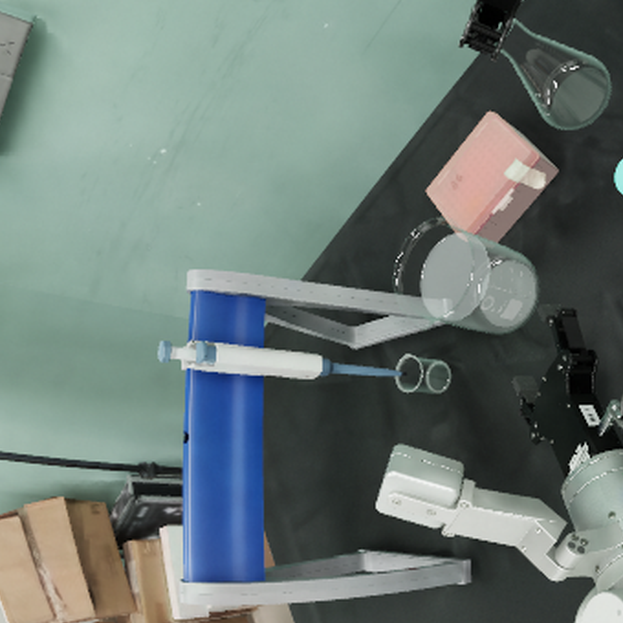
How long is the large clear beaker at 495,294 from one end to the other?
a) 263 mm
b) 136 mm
b) 136 mm
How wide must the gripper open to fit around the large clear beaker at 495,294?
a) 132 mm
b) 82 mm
b) 82 mm
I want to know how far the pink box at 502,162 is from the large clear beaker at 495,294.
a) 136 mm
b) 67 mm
a) 136 mm
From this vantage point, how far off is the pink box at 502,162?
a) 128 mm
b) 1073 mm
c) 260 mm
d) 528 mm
d) 528 mm
